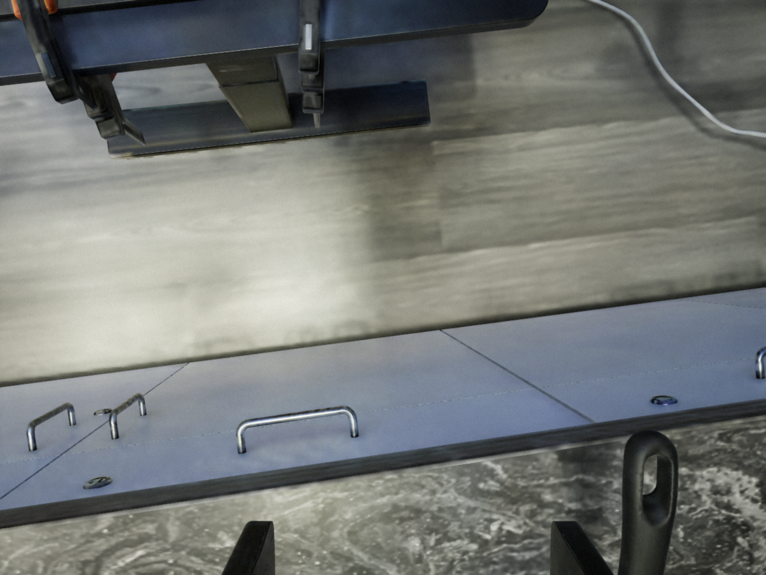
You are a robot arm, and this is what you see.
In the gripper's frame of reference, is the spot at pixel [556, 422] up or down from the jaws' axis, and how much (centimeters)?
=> The TCP, moving up or down in the end effector's frame to center on the spot at pixel [556, 422], needs to go 7.1 cm down.
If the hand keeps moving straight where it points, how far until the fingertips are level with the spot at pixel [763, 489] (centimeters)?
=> 27.8 cm or so.
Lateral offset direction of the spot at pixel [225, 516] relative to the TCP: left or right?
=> The spot at pixel [225, 516]? left.
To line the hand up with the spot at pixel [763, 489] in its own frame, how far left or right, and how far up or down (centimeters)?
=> Go 27.1 cm to the right and 9.9 cm down.
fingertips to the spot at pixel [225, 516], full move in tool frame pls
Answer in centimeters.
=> The fingertips will meet the spot at pixel [225, 516] after a gripper-frame move of 11.4 cm to the left, 10.4 cm down and 24.4 cm forward.
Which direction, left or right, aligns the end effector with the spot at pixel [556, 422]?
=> Hmm, right.
